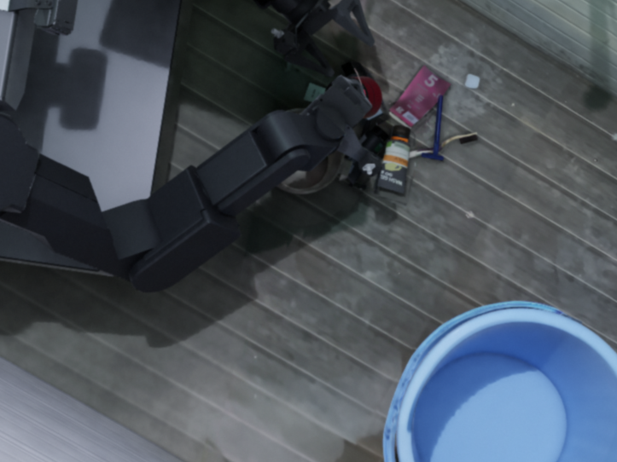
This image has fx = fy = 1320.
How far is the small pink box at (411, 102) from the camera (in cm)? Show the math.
True size: about 10.6 cm
Opposite edges: (395, 120), (437, 76)
Apparent size = sqrt((437 - 395)^2 + (120 - 76)^2) = 61 px
Distance from the camera = focal length * true size / apparent size = 1320 * 10.6 / 61 = 229.4 cm
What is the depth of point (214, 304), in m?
2.276
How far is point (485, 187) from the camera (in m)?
2.352
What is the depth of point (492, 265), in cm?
234.9
